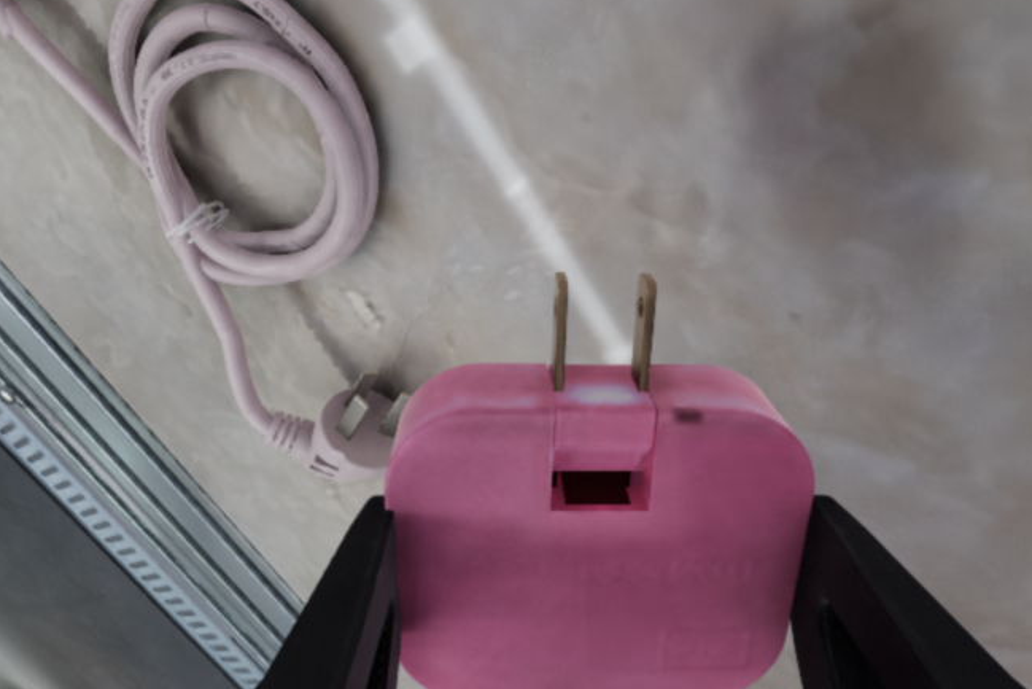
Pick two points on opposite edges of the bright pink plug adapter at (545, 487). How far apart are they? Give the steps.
True size ≈ 6.4 cm
Opposite edges: (385, 487), (814, 487)
Size in pixels = 814 - 385 = 429 px
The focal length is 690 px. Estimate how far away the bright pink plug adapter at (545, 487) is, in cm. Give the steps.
Depth = focal length * true size / size in pixels = 690 * 6.4 / 429 = 10.3 cm
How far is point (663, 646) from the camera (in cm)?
11.3
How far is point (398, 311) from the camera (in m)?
0.23
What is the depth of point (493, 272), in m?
0.21
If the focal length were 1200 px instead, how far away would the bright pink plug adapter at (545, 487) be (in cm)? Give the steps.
Depth = focal length * true size / size in pixels = 1200 * 6.4 / 429 = 17.9 cm
